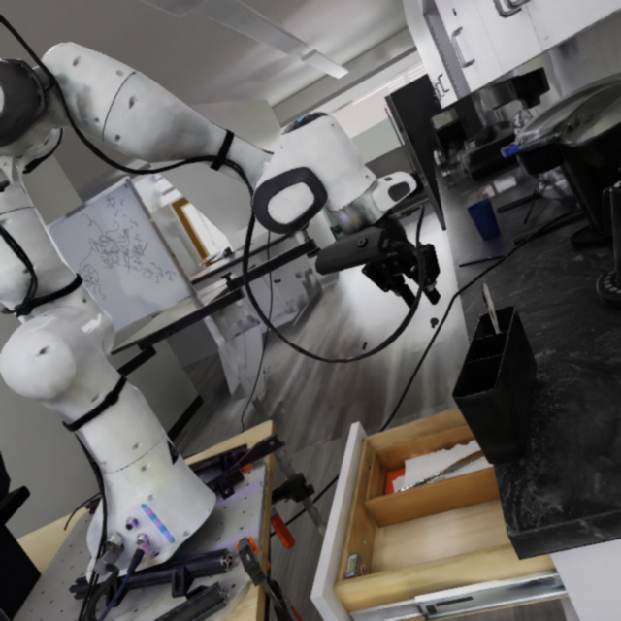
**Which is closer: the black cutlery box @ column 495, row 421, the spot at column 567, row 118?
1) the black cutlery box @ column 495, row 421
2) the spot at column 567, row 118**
1

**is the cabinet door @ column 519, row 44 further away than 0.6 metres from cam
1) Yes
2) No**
1

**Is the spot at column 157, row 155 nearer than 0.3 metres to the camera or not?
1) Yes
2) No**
2

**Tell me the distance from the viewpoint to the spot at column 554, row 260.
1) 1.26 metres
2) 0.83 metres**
1

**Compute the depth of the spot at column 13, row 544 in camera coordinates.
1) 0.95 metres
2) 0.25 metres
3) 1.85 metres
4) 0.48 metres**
1

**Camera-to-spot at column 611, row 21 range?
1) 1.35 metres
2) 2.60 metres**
1

